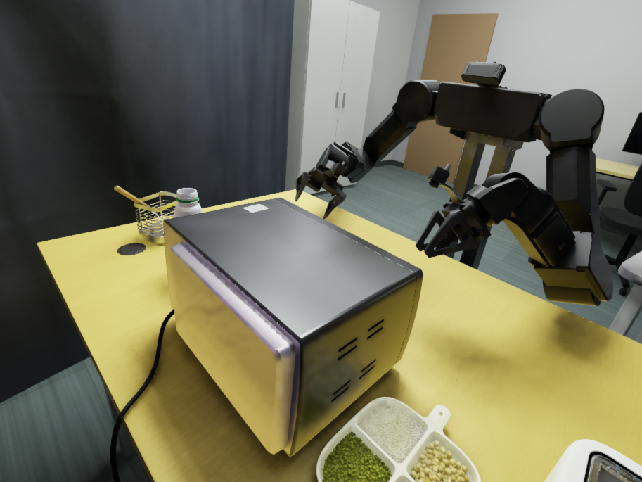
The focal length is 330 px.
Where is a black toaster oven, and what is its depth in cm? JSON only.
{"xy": [345, 319], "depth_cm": 35.7}
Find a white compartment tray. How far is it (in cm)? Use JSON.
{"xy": [399, 470], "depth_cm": 38.6}
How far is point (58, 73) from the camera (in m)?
0.981
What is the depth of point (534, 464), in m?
0.432
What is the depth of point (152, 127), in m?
1.284
